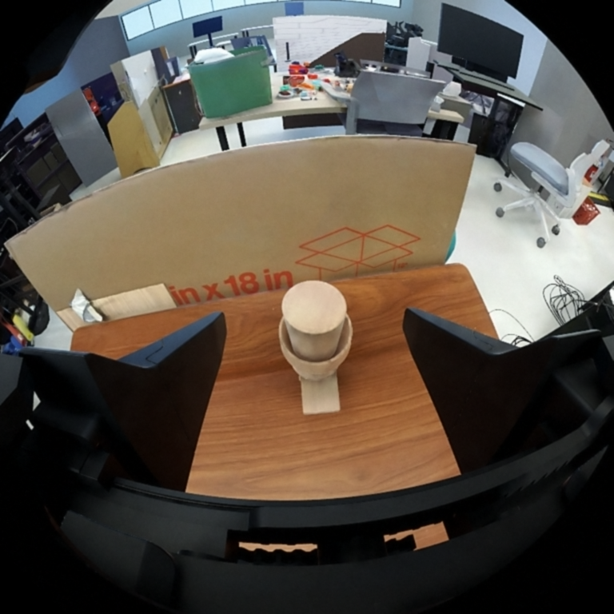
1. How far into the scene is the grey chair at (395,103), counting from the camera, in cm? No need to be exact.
87cm
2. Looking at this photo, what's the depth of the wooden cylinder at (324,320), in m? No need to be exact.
0.12m
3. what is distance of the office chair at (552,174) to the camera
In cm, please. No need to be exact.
99cm
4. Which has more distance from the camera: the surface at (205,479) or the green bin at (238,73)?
the green bin at (238,73)
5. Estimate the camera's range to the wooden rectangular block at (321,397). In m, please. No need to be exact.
0.20m
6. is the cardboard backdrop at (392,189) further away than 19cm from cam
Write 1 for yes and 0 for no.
1
